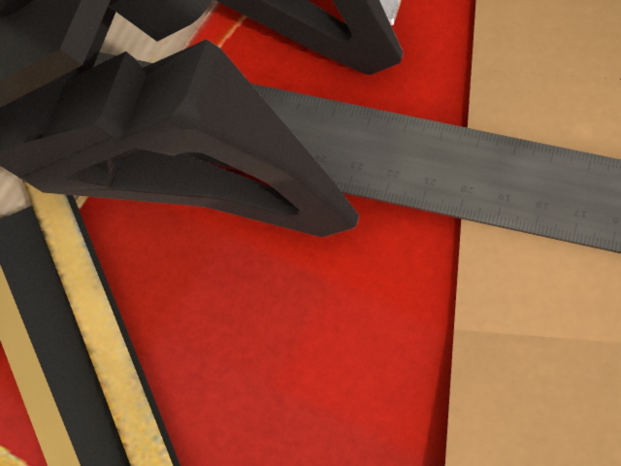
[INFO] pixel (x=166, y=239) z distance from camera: 38.3 cm
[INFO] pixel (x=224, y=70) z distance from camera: 31.4 cm
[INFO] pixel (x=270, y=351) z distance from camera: 36.5 cm
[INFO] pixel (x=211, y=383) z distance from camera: 36.2 cm
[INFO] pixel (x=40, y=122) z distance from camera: 33.6 cm
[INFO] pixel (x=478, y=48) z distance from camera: 40.4 cm
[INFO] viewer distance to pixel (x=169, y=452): 35.1 cm
